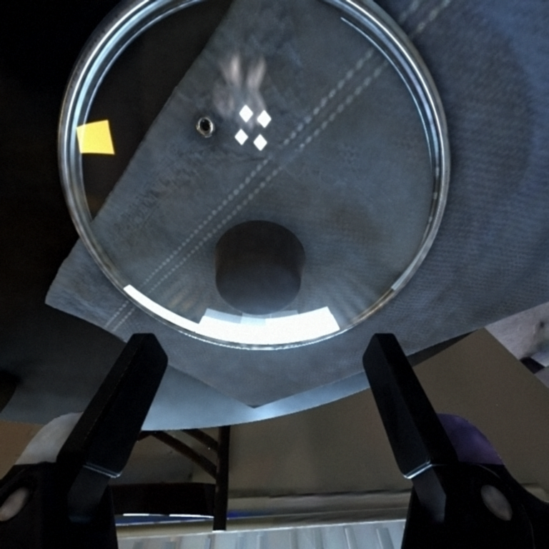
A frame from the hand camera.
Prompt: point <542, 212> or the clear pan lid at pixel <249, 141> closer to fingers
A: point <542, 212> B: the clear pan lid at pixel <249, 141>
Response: B: the clear pan lid at pixel <249, 141>

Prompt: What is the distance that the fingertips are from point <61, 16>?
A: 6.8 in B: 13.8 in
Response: A: 6.8 in

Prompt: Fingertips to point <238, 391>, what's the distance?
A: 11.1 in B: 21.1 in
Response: A: 11.1 in

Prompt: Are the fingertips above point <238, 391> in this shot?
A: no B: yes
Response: B: yes

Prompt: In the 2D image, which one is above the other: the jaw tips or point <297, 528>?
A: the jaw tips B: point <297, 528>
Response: A: the jaw tips

